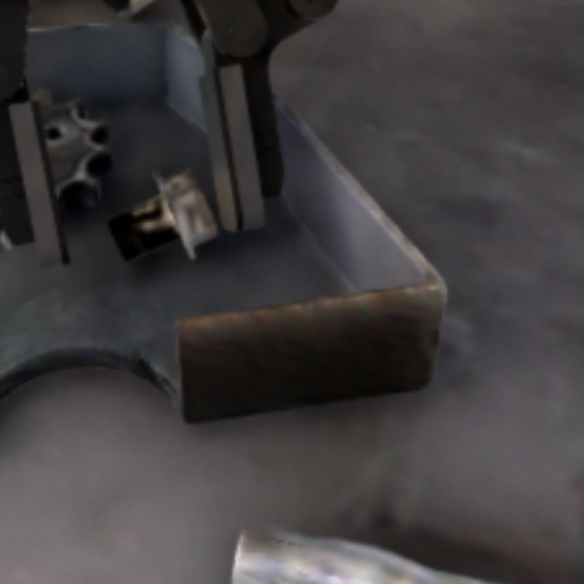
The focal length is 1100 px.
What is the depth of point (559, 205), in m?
0.291
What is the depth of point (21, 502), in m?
0.231
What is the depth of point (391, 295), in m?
0.222
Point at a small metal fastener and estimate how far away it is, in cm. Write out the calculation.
Pixel: (158, 215)
Endpoints: (116, 244), (206, 199)
Span in pixels = √((206 − 116)² + (244 − 199)²) = 101 px
True span ≈ 2.4 cm
Distance from the camera = focal length × true span / span in pixels = 1100 × 2.4 / 101 = 26.1 cm
